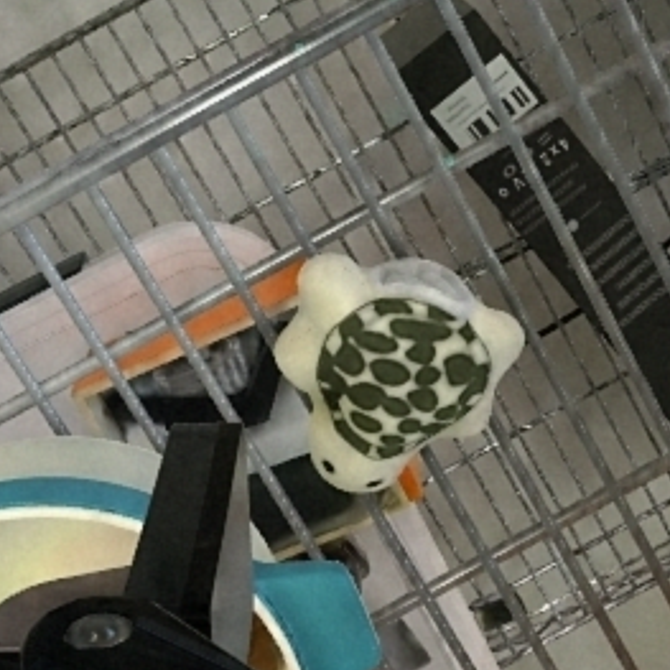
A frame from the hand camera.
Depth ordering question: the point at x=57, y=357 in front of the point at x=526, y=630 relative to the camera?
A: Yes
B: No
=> B
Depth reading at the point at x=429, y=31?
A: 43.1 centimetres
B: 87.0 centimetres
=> B
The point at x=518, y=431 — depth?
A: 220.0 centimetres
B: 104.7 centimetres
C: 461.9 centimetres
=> B
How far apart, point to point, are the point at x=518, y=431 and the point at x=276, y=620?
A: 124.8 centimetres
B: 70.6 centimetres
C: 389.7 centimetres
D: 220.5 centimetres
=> B
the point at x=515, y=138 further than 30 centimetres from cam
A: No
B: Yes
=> B
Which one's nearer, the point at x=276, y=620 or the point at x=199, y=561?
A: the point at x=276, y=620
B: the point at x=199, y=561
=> B
